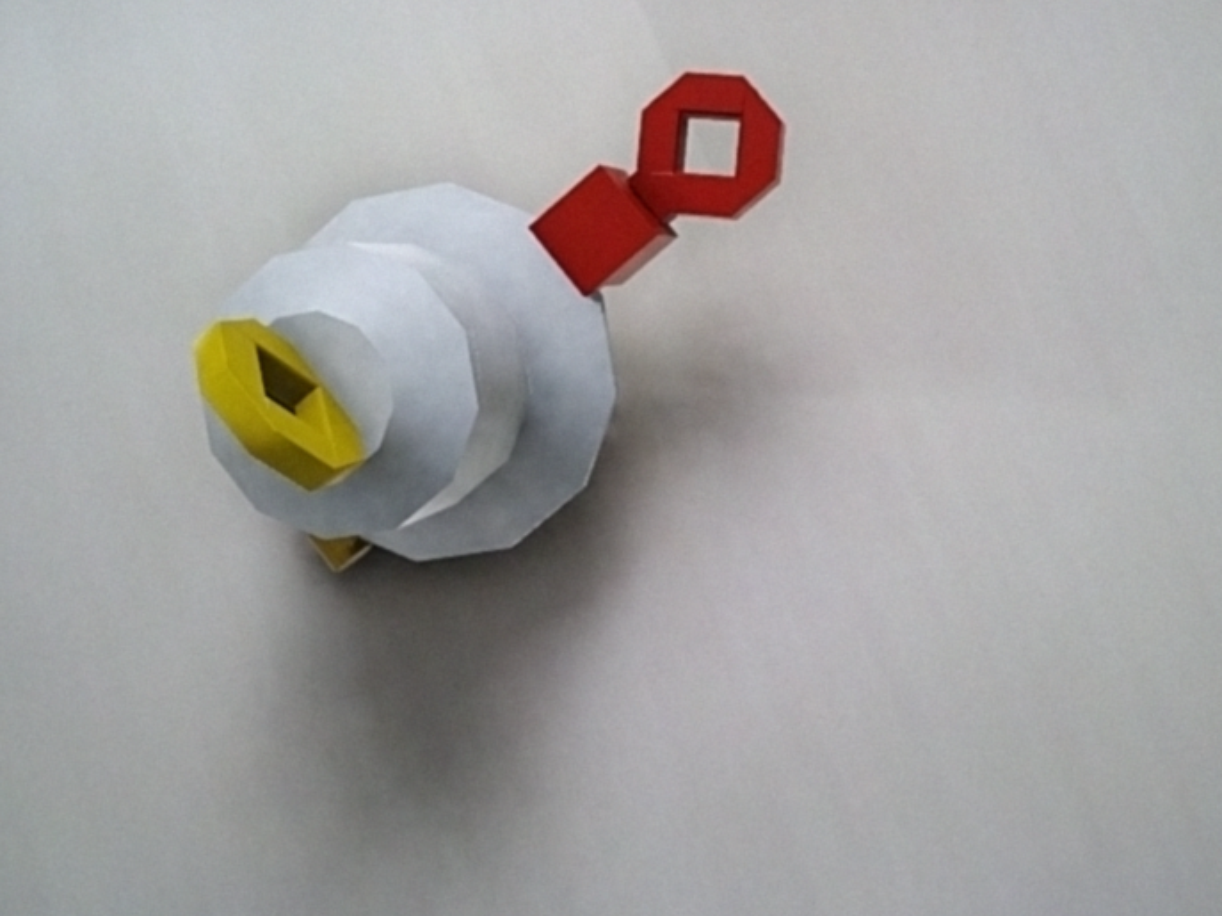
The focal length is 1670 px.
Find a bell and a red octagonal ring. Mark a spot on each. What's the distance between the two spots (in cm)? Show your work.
Bell: at (497, 333), depth ≈ 30.0 cm
Red octagonal ring: at (735, 200), depth ≈ 32.8 cm
Gap in the image plane ≈ 5.1 cm
Depth gap = 32.8 - 30.0 = 2.8 cm
Distance = √(gap in the image plane² + depth gap²) = √(5.1² + 2.8²) = 5.8 cm
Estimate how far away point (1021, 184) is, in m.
0.394
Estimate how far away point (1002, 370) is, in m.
0.382
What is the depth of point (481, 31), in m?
0.381
